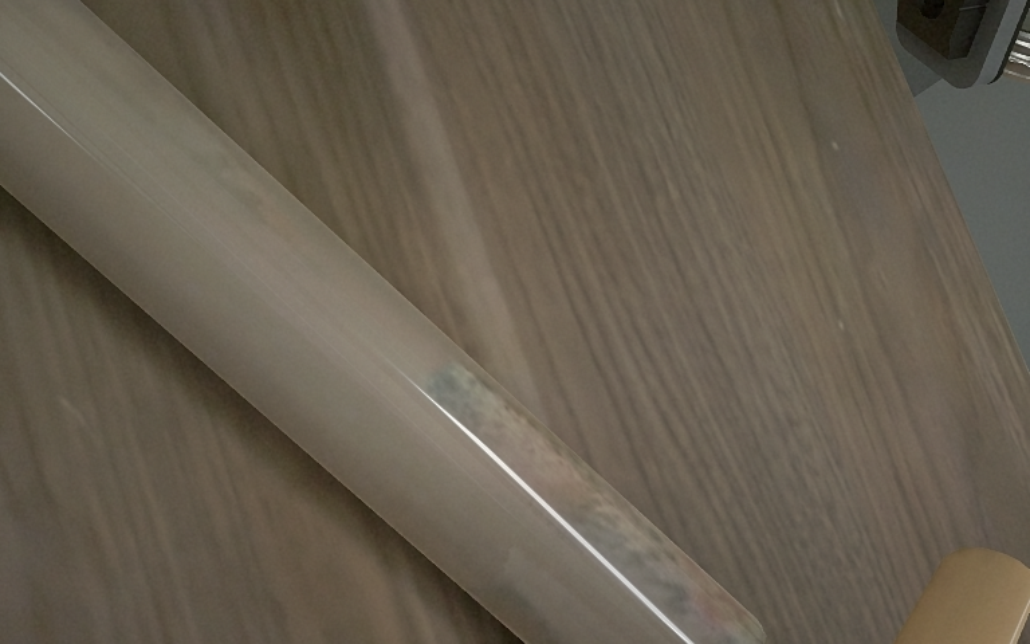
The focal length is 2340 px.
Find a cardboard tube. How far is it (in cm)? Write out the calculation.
Location: (166, 208)
Opposite edges: (283, 430), (404, 297)
Apparent size = sqrt((404 - 283)^2 + (430 - 297)^2) = 180 px
Actual size: about 3.6 cm
Depth = focal length * actual size / apparent size = 2340 * 3.6 / 180 = 46.8 cm
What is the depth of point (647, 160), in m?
0.61
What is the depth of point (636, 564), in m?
0.48
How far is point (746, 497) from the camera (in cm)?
58.0
